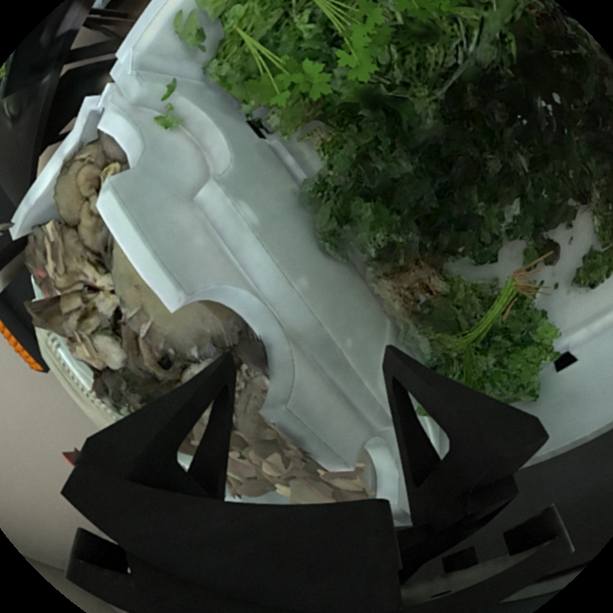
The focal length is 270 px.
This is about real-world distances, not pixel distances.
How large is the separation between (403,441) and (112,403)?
1.099 feet

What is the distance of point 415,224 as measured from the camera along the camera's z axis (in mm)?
235

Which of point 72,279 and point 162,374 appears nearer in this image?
point 72,279

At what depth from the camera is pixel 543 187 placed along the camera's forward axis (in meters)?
0.177

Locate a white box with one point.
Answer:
[166, 206]

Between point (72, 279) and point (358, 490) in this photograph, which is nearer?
point (72, 279)

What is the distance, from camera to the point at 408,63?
12.6 centimetres

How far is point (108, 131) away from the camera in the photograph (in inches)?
5.71

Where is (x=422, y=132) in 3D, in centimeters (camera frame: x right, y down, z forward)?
(9.3, -13.8, 16.6)

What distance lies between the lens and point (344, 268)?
0.265m

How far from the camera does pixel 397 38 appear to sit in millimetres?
116

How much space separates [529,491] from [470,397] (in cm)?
56.4

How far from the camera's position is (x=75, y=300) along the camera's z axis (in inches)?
8.62

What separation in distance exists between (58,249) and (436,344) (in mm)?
410

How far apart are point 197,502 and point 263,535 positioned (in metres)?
0.013

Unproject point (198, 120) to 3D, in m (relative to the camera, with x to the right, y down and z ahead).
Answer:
(-0.098, -0.165, 0.184)

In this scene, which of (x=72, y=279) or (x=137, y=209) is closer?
(x=137, y=209)

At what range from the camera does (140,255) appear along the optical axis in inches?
5.37
